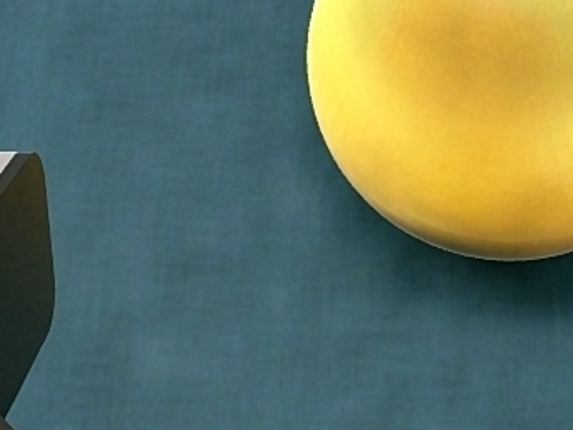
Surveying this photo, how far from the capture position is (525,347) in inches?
10.52

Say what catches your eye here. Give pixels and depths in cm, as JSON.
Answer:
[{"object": "yellow pear", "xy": [523, 52], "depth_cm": 20.8}]

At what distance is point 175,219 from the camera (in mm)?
286

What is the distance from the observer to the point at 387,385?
0.880 ft

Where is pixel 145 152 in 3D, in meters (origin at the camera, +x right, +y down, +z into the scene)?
(-0.031, -0.014, 0.292)

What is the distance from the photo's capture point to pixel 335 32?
0.767ft

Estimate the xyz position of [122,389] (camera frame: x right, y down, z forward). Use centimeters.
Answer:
(-3.3, 3.5, 27.5)

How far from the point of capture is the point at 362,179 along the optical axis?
24.3 centimetres

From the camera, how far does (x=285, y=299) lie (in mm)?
277

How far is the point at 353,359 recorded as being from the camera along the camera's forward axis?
0.271 meters

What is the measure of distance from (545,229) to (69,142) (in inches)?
4.50

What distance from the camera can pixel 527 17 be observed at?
0.204m

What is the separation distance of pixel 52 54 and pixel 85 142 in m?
0.024

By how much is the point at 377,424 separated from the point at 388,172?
0.059 metres

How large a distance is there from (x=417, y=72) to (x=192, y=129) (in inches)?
3.37

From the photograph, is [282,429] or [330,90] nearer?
[330,90]
